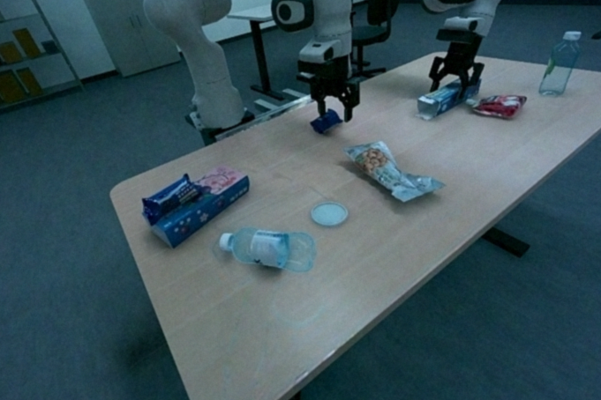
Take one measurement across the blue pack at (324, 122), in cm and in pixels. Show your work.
True size ≈ 8.3 cm
Edges: (315, 131), (337, 113)
Size in the image = √((337 − 315)² + (131 − 113)²) = 28 px
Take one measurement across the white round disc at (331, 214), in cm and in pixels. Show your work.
True size ≈ 7.4 cm
Edges: (310, 214), (348, 214)
Size in the image = 348 − 310 = 38 px
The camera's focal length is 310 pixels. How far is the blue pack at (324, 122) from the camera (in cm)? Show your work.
Depth = focal length × true size / size in the image = 310 × 8.3 / 28 = 91.9 cm
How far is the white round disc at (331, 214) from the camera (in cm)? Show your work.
Depth = focal length × true size / size in the image = 310 × 7.4 / 38 = 60.4 cm
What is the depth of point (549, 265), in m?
1.251
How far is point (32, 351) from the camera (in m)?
1.256
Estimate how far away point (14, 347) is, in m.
1.283
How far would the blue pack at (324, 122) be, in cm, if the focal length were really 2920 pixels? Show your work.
Depth = focal length × true size / size in the image = 2920 × 8.3 / 28 = 865.6 cm
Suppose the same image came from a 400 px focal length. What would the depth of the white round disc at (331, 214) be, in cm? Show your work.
Depth = focal length × true size / size in the image = 400 × 7.4 / 38 = 77.9 cm
